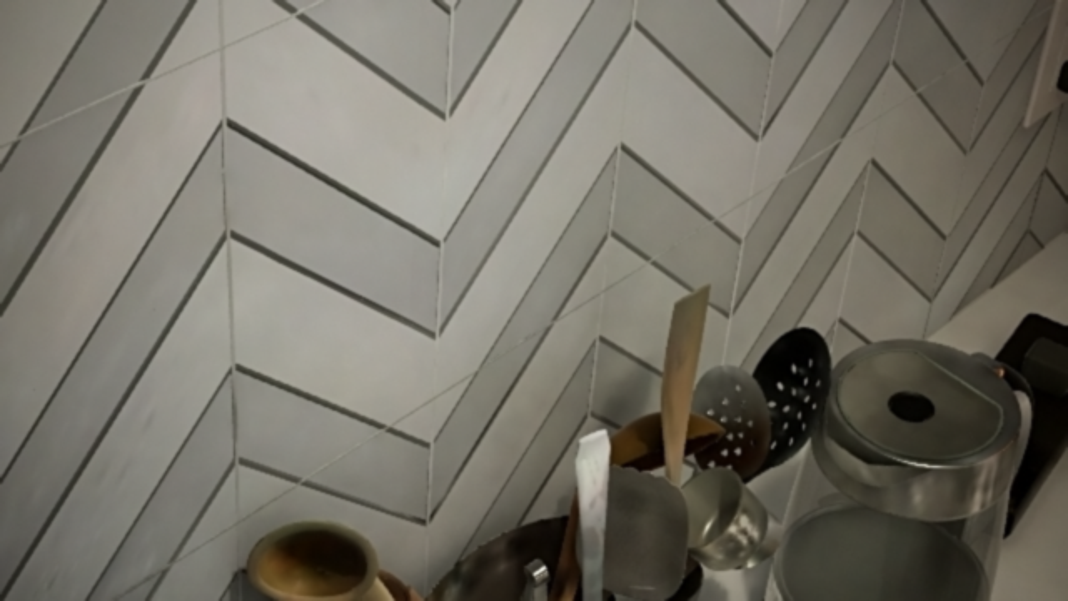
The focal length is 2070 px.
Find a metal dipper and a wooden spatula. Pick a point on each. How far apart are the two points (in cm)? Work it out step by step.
Metal dipper: at (723, 494), depth ~ 133.9 cm
Wooden spatula: at (693, 324), depth ~ 125.3 cm
Offset in the image plane ~ 11.4 cm
Depth offset = 133.9 - 125.3 = 8.6 cm
Total distance = sqrt(offset in the image plane**2 + depth offset**2) = sqrt(11.4**2 + 8.6**2) = 14.3 cm
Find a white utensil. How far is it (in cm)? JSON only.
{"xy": [593, 511], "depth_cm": 123.2}
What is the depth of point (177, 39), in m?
0.908
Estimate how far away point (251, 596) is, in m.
1.164
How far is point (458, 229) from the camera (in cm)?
114.5
